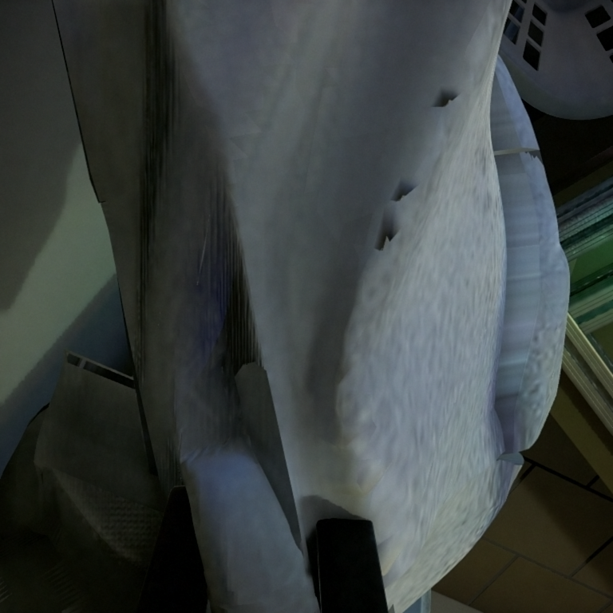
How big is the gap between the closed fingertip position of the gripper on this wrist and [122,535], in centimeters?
2.3

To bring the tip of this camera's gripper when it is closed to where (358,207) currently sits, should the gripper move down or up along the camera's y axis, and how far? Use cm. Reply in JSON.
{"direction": "up", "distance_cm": 4.3}

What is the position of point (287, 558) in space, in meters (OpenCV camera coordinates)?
(-0.002, 0.025, 0.070)

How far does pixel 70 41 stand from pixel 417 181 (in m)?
0.06

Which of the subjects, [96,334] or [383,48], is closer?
[383,48]

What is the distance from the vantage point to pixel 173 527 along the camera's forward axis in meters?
0.08

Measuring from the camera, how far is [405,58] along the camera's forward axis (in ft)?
0.28

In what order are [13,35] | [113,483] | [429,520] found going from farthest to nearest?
[13,35], [113,483], [429,520]

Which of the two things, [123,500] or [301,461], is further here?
[123,500]

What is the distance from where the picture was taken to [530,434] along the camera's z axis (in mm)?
155

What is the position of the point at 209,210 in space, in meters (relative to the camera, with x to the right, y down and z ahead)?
(-0.011, -0.011, 0.079)

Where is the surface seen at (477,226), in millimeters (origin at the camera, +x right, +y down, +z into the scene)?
(27, -13, 115)

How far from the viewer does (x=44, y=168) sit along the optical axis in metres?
0.32

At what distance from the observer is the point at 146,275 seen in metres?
0.10

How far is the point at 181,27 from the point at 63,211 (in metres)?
0.31

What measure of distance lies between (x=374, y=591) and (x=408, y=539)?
17 mm

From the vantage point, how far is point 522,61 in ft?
2.41

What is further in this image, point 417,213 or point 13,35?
point 13,35

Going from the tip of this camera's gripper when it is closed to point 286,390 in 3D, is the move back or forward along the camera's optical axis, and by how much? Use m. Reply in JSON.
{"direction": "back", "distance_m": 0.017}

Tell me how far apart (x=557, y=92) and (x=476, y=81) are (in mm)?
712

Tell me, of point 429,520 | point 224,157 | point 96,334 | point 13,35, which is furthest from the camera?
point 96,334

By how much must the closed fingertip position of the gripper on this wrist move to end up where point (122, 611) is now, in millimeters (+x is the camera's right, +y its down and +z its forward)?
(-20, 9, 0)

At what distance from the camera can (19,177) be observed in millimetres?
295

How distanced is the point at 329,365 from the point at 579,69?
0.81 meters

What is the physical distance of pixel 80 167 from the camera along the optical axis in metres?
0.36

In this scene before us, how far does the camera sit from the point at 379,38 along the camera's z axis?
0.09 metres
